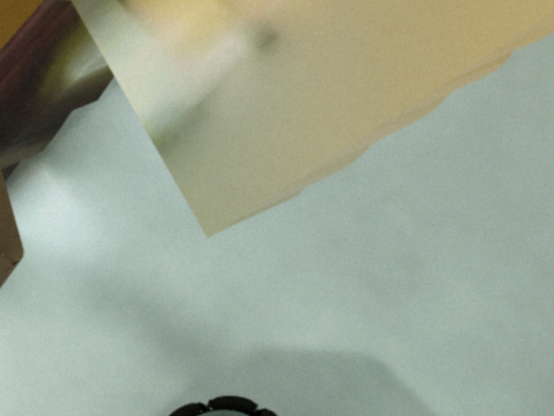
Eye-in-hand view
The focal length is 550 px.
(1) Is the spot at (227, 400) less than 400 mm from the camera? Return a boolean.
Solution: False
(2) How far is the spot at (3, 216) from where the picture was taken? (Unit: mm) Number only.
Solution: 72
(3) Could you work out the distance between the spot at (216, 402) and the spot at (3, 216)? (Unit: mm) Number only.
Solution: 864
(4) If I drew a straight line from the spot at (3, 185) to the spot at (226, 410), how long would it be? (Unit: mm) Number only.
Solution: 851
(5) Depth estimate for the spot at (3, 185), please. (Unit: mm) Number only.
Solution: 73
(6) Please report the distance between the lens and the spot at (226, 410). (Unit: mm) Number only.
Solution: 860
